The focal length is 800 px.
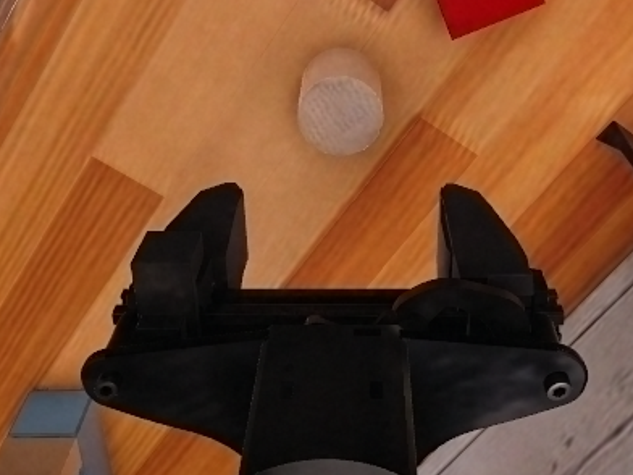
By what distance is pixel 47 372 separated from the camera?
0.363 m

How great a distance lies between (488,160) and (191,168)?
0.375 ft

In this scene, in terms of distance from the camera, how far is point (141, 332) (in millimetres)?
172

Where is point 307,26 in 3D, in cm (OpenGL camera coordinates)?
(-0.3, 7.4, -27.6)

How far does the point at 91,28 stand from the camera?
0.280m

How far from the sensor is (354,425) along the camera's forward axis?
0.449 ft

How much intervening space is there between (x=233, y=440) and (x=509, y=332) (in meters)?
0.063

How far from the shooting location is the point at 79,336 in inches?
13.86

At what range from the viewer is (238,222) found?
0.206m

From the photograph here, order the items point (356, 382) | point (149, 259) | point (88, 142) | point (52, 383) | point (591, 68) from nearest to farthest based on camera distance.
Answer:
point (356, 382) → point (149, 259) → point (591, 68) → point (88, 142) → point (52, 383)

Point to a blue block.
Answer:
[49, 404]

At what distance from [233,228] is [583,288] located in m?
0.190

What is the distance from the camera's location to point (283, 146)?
30.1 cm

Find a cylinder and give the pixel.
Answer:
[335,113]

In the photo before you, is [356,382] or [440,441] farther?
[440,441]

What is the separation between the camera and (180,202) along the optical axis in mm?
316

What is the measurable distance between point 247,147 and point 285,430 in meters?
0.179

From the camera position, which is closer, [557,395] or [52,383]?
[557,395]

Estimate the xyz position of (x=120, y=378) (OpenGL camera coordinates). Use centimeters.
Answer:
(-3.9, -2.8, -16.4)
